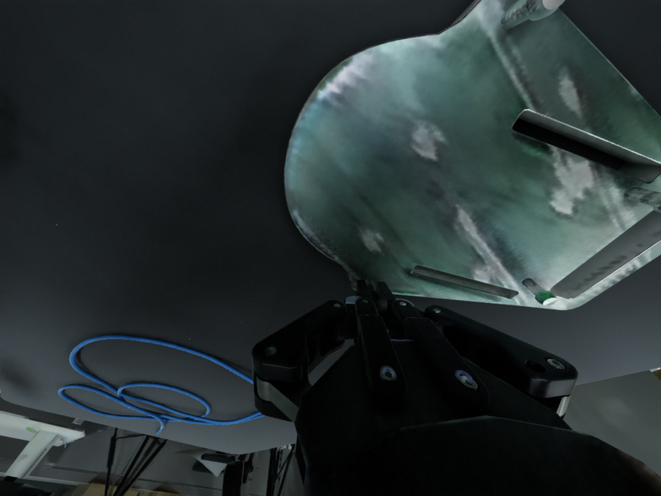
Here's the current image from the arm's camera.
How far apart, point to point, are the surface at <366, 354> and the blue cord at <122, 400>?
Roughly 62.2cm.
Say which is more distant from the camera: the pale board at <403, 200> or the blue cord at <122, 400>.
The blue cord.
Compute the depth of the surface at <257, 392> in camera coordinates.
Roughly 8.0cm.
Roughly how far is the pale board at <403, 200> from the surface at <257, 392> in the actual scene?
Roughly 13.0cm.
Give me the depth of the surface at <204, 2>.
Roughly 9.9cm.
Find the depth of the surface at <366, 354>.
Roughly 7.6cm.
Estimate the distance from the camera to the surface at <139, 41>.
Roughly 10.8cm.
